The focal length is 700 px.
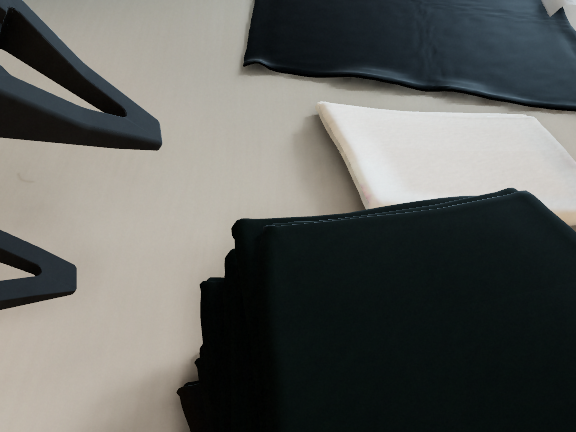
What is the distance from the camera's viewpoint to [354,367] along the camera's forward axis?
268 millimetres

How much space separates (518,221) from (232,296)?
0.142 m

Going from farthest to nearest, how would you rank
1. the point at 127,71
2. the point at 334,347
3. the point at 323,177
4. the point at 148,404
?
the point at 127,71 > the point at 323,177 > the point at 148,404 > the point at 334,347

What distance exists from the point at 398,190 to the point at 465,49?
0.236 metres

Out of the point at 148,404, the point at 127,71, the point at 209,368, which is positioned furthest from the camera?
the point at 127,71

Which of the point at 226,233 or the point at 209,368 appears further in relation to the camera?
the point at 226,233

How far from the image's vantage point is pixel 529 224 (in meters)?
0.332

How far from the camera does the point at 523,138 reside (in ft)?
1.699

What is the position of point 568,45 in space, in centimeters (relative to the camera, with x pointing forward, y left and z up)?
(66.1, -26.9, 16.4)

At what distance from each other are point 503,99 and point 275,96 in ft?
0.627

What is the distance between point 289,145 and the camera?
50.2cm

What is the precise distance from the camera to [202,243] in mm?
423

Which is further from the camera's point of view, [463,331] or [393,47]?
[393,47]

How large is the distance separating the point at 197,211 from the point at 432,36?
1.041 feet

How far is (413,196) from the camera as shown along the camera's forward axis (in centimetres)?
45.4

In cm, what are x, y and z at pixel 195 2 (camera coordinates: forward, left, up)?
(63.4, 8.3, 19.2)

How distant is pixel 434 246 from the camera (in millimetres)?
323

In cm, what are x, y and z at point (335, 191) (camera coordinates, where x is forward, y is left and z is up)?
(47.2, -3.2, 1.7)

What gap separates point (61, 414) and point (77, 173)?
172 mm

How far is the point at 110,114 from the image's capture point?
24.0 centimetres

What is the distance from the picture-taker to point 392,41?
0.622m

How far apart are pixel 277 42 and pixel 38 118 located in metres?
0.406

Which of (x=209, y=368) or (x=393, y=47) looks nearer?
(x=209, y=368)
